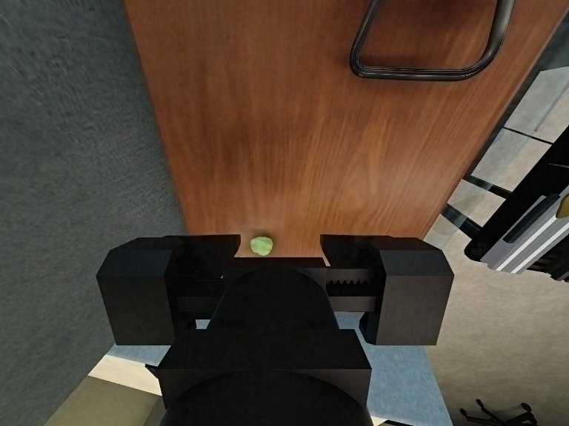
Prompt: Can you tell if the point at [132, 151] is more than 100mm away from the camera?
A: Yes
B: No
Response: A: Yes

Prompt: Can you see whether the point at [445, 275] or the point at [364, 83] is farther from the camera?
A: the point at [445, 275]
B: the point at [364, 83]
Response: B: the point at [364, 83]

Prompt: Compared with the point at [421, 322], is the point at [462, 97] farther from the camera?
A: Yes
B: No
Response: A: Yes

Prompt: Based on this photo, what's the distance between the point at [421, 322] and the point at [462, 97]?
A: 462mm
B: 217mm
Response: B: 217mm

Prompt: Any idea how far the point at [445, 275] is from the point at [132, 151]?
A: 177mm
B: 568mm
C: 317mm
Response: C: 317mm

Prompt: Is it the point at [413, 359] or the point at [288, 258] that's closer to the camera?
A: the point at [413, 359]
B: the point at [288, 258]
Response: B: the point at [288, 258]

Prompt: Can you measure the point at [413, 359] to the point at [364, 83]?
A: 898mm
B: 419mm
Response: B: 419mm

